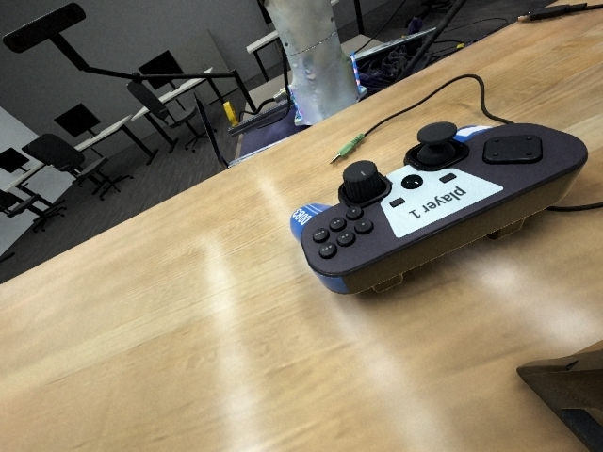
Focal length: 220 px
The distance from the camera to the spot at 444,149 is 12cm.
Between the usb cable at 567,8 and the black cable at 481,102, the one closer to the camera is the black cable.
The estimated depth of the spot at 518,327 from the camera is 10cm.
